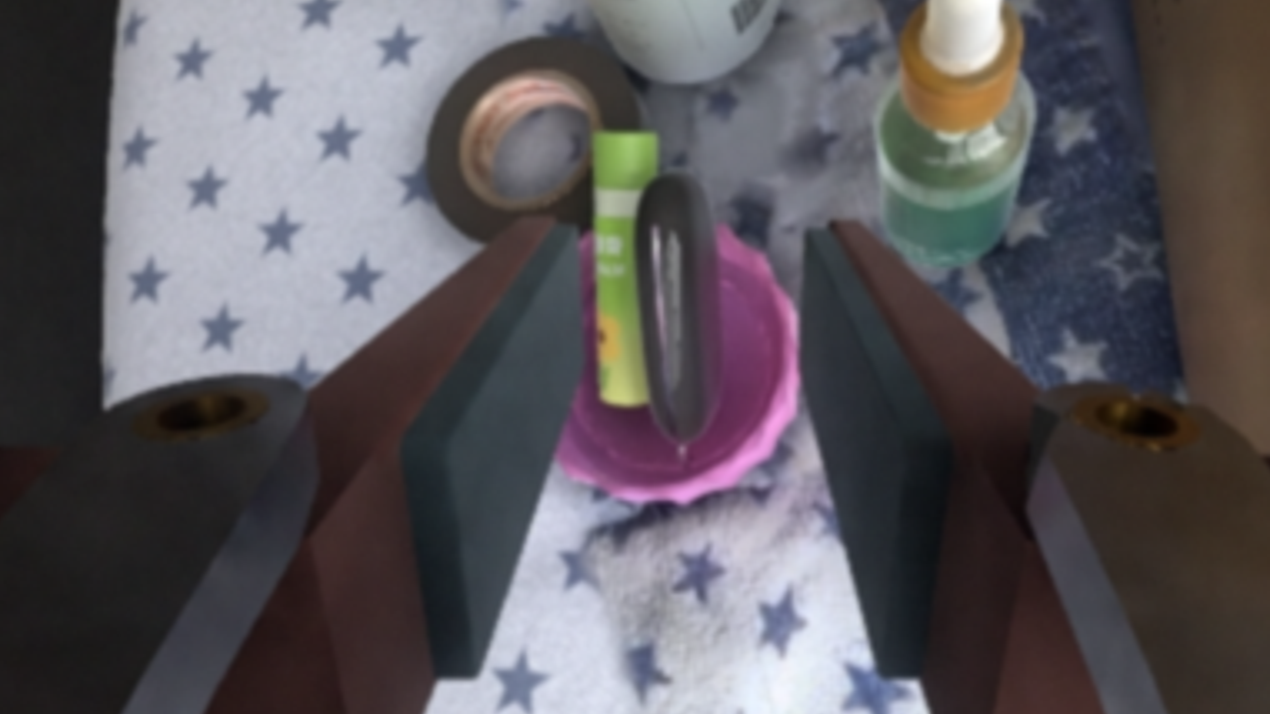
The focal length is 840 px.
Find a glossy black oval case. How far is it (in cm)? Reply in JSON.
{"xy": [675, 268], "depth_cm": 17.4}
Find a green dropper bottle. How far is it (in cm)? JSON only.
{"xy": [961, 211], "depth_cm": 17.0}
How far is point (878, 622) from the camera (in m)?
0.061
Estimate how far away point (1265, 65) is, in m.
0.134
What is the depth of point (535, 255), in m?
0.092
